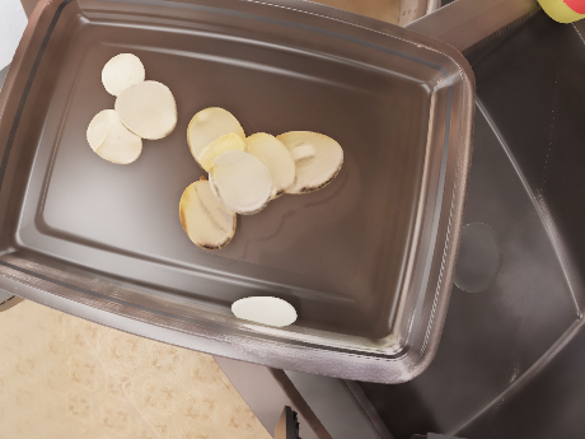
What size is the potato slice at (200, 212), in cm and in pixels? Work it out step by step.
Real size ≈ 4.6 cm
Edges: (183, 192), (227, 243)
Size in the image = sqrt((227 - 183)^2 + (243 - 192)^2) = 67 px
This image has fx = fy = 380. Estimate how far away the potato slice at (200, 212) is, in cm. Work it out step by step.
Depth = focal length * real size / size in the image = 380 * 4.6 / 67 = 26.1 cm
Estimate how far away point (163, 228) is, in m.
0.259
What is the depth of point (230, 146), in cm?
25.2
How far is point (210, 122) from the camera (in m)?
0.258
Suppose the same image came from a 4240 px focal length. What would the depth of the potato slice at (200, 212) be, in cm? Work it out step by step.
Depth = focal length * real size / size in the image = 4240 * 4.6 / 67 = 291.1 cm
